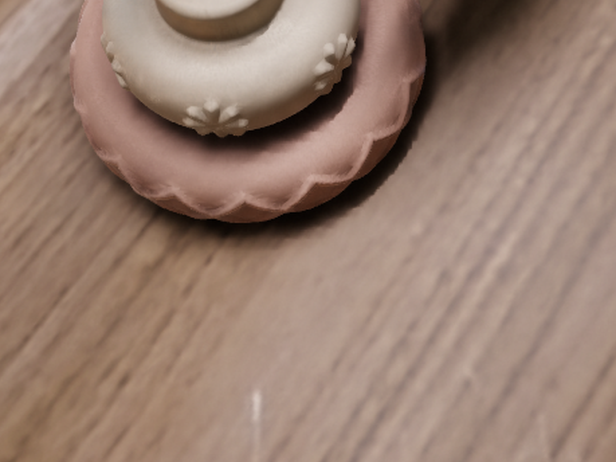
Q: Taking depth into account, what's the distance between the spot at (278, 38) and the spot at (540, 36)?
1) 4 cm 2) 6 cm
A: 2
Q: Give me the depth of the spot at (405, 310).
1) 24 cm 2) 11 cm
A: 1
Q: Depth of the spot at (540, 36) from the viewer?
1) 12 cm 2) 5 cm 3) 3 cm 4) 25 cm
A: 4
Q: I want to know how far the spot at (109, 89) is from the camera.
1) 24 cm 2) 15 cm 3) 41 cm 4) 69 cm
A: 1
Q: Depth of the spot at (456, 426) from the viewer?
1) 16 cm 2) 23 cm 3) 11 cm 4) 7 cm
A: 2
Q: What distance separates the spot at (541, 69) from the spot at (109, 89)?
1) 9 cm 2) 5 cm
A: 1
